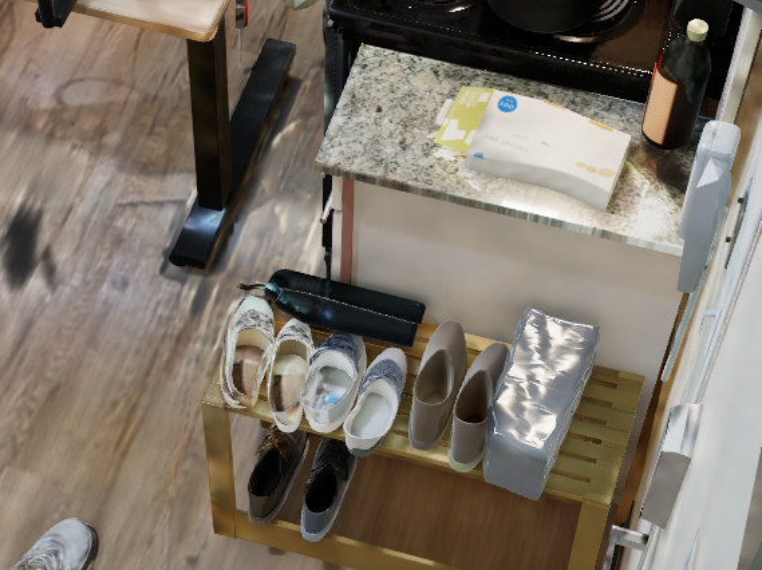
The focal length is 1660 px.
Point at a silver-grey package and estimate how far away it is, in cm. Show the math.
Position in the image: (513, 450)
Endpoints: (504, 488), (564, 319)
Apparent span = sqrt((564 - 504)^2 + (488 - 319)^2) = 179 px
Actual span ≈ 29.9 cm
Distance from the camera = focal length * actual span / apparent span = 1660 * 29.9 / 179 = 277.3 cm
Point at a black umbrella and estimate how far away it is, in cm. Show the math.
Position in the image: (352, 316)
Endpoints: (276, 299), (414, 338)
Apparent span = sqrt((414 - 276)^2 + (338 - 299)^2) = 143 px
Actual span ≈ 25.3 cm
Distance from the camera = focal length * actual span / apparent span = 1660 * 25.3 / 143 = 293.7 cm
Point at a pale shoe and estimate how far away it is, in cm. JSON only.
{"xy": [249, 349], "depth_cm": 291.8}
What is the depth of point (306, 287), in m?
2.941
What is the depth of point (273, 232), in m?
3.672
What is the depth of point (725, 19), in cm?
256.8
